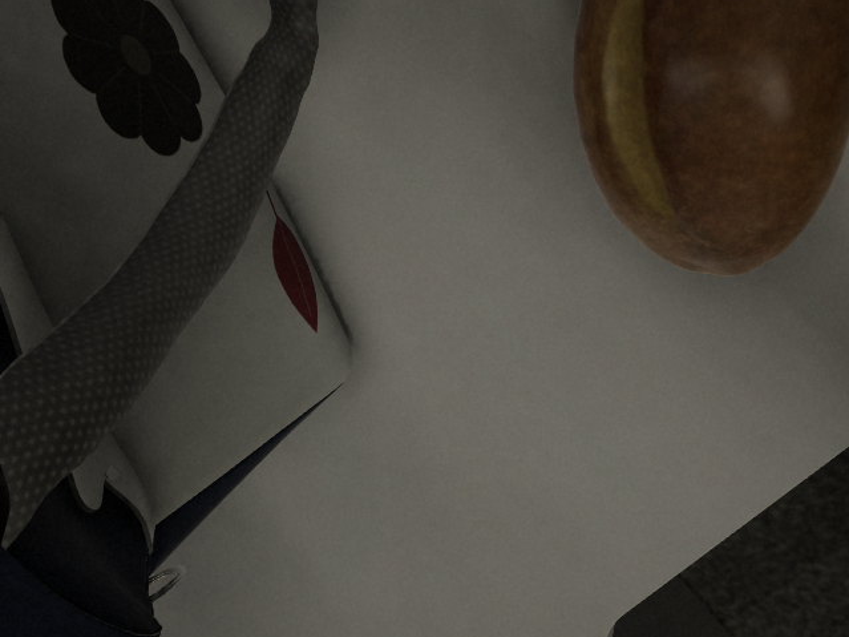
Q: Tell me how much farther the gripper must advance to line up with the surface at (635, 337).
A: Still 0.167m.
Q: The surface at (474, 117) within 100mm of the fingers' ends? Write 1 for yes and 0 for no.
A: 0
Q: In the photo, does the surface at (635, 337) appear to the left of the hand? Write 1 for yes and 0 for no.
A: 0
